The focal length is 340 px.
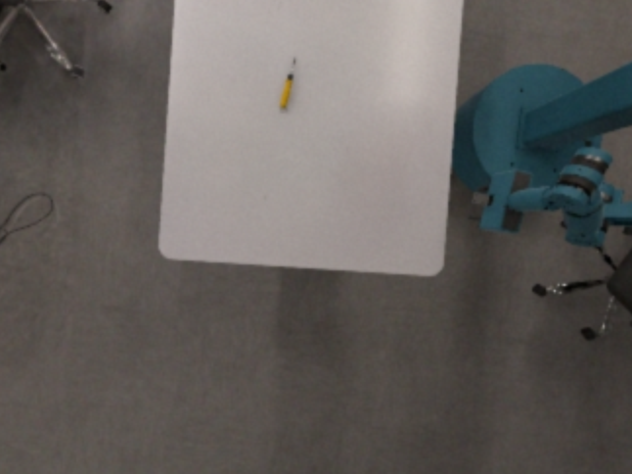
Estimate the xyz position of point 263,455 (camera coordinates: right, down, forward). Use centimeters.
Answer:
(-26.5, 106.5, 168.9)

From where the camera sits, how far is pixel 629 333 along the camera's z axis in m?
1.824

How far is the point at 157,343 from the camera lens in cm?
162.5

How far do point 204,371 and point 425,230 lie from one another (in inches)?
50.13

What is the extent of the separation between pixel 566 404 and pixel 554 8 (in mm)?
1986

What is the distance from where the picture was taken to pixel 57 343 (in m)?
1.585

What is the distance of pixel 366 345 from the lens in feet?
5.616

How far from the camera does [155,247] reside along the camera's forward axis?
5.272 feet

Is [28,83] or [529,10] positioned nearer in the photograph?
[28,83]

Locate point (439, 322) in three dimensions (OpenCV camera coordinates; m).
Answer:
(0.607, 0.419, 1.738)

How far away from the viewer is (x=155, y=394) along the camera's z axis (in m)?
1.633

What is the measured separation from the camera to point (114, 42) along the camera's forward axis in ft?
5.099

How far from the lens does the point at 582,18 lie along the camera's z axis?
1742 millimetres

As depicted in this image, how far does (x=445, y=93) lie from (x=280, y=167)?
0.510m

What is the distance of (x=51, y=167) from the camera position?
5.091 feet

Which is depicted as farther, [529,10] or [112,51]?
[529,10]

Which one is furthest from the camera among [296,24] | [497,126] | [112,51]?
[112,51]

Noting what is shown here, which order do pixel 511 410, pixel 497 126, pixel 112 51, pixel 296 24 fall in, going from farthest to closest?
pixel 511 410, pixel 112 51, pixel 497 126, pixel 296 24

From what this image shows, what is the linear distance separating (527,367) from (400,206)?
137.2 centimetres

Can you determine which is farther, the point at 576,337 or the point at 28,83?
the point at 576,337

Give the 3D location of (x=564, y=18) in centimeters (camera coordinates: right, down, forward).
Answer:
(123.4, -109.4, 173.5)

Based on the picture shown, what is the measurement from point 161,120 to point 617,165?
7.468 feet

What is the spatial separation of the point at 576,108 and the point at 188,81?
1254mm
